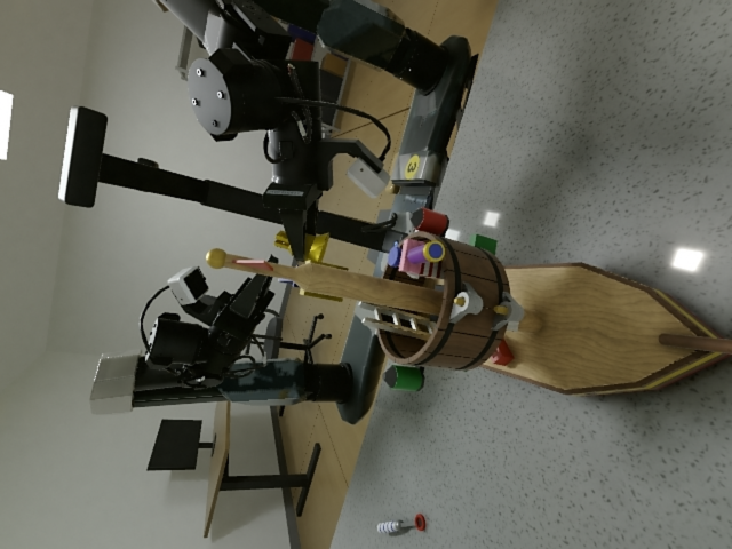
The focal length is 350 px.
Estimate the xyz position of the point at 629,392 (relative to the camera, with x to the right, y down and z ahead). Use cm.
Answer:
(20.2, 9.1, 26.5)

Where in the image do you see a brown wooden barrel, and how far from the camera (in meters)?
(476, 335), 0.238 meters

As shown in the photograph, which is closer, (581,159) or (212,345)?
(581,159)

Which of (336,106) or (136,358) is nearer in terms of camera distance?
(336,106)

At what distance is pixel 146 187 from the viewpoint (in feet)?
1.736

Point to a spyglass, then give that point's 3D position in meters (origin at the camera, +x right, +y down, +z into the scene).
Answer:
(436,254), at (0.040, -0.011, 0.196)

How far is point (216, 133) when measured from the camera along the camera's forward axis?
29.8 cm

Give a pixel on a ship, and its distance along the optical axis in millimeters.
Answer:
(625, 335), 253 millimeters

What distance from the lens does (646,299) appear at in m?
0.245

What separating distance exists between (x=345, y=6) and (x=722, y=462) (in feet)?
2.129

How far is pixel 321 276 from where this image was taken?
23.4 centimetres

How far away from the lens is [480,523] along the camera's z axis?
0.364 m

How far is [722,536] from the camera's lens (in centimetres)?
20.7

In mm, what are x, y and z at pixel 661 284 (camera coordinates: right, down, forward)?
(222, 7, 260)

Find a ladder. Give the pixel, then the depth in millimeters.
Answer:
(374,323), 270 millimeters

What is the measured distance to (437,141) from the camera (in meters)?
0.642

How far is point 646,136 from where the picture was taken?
0.291 metres

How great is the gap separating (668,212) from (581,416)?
178 millimetres

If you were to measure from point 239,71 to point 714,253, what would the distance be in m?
0.369

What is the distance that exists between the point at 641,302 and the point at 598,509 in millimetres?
165

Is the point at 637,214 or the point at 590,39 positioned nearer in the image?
the point at 637,214
